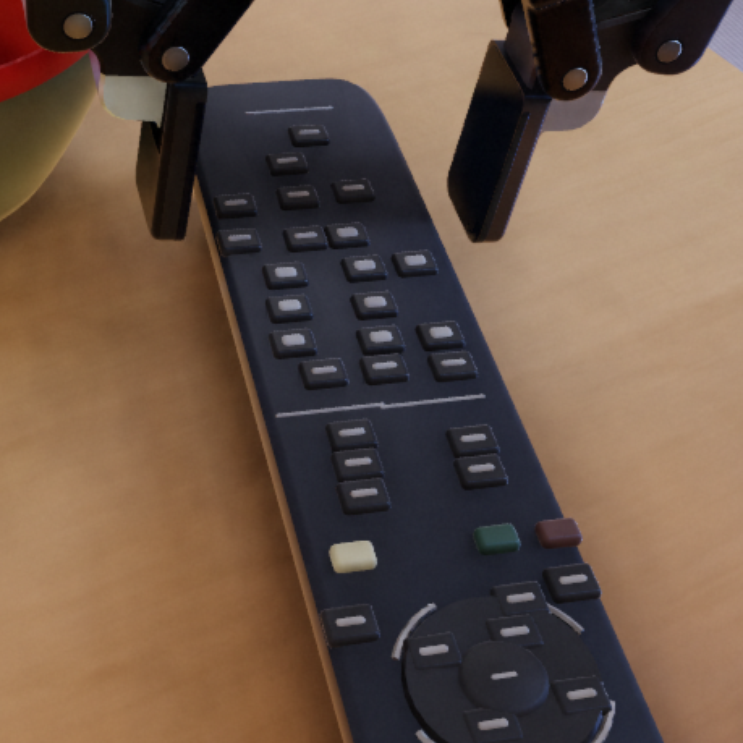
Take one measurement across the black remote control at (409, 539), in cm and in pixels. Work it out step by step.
Real size ≈ 4.7 cm
Edge pixels: (298, 572), (556, 498)
Apparent size = √((556 - 298)² + (572 - 498)²) = 268 px
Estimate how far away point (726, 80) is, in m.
0.406
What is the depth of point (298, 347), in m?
0.276
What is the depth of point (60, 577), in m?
0.270
